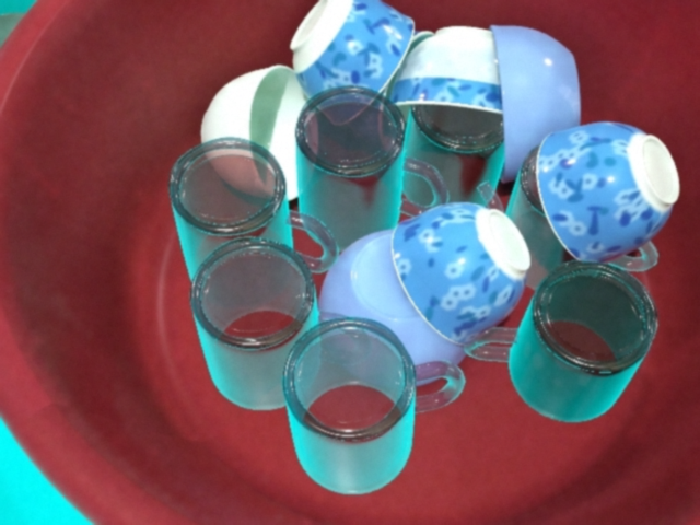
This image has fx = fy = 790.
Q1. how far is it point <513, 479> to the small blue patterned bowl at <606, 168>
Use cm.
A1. 17.1 cm

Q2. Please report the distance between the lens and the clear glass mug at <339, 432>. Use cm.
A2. 34.6 cm

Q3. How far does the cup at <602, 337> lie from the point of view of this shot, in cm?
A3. 38.4 cm

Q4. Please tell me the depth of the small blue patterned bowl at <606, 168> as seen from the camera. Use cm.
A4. 40.0 cm

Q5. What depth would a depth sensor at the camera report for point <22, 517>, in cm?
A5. 41.8 cm

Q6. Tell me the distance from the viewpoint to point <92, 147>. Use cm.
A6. 42.6 cm

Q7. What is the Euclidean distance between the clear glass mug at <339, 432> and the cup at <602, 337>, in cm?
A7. 13.9 cm

